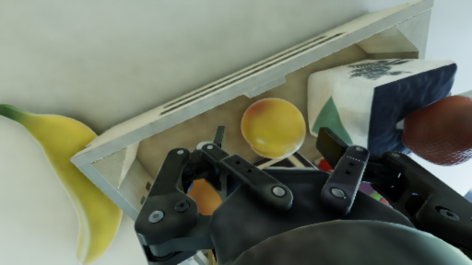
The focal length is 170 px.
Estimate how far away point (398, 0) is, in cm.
18.6
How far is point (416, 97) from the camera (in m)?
0.130
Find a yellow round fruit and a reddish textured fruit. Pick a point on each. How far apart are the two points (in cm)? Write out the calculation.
Yellow round fruit: pixel (281, 135), depth ~ 14.1 cm
Reddish textured fruit: pixel (422, 130), depth ~ 11.9 cm
Offset across the image ~ 9.3 cm
Depth offset = 14.1 - 11.9 = 2.2 cm
Distance = sqrt(offset across the image**2 + depth offset**2) = sqrt(9.3**2 + 2.2**2) = 9.6 cm
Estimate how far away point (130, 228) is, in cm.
21.6
